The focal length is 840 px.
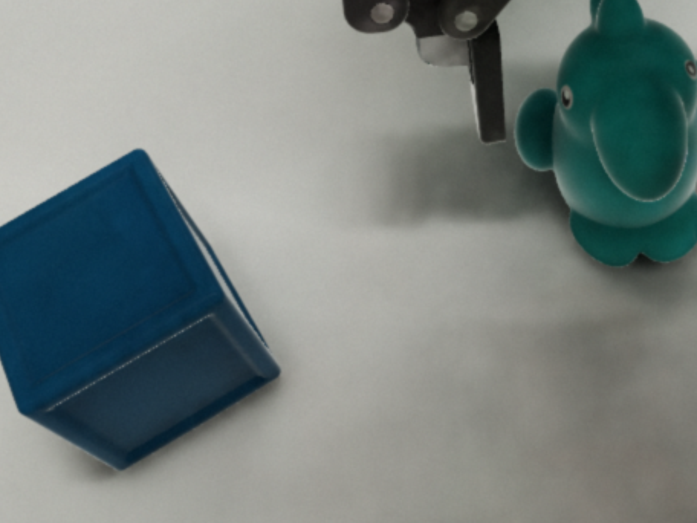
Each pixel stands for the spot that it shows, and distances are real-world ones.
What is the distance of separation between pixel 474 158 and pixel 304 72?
7.2 cm

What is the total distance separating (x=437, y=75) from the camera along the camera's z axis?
28.5 cm

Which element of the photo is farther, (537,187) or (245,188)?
(245,188)

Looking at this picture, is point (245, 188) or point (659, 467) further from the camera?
point (245, 188)

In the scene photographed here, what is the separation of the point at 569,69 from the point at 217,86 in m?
0.143

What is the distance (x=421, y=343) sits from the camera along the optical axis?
0.789 ft

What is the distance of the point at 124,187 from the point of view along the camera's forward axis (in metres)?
0.220

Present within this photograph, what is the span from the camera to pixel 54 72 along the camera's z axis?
32.2 cm

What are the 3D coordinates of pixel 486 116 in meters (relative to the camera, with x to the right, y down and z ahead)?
(0.035, -0.036, 0.212)

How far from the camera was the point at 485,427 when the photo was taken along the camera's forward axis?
8.88 inches

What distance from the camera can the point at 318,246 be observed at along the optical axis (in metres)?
0.262

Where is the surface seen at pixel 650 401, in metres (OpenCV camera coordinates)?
(0.079, 0.037, 0.220)

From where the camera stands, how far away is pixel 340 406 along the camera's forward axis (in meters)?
0.237

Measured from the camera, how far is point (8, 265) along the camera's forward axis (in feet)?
0.709

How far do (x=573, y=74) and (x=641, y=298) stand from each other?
0.230 ft

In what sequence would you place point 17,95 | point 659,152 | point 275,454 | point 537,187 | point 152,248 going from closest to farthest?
point 659,152, point 152,248, point 275,454, point 537,187, point 17,95

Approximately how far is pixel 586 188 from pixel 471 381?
6.1 centimetres
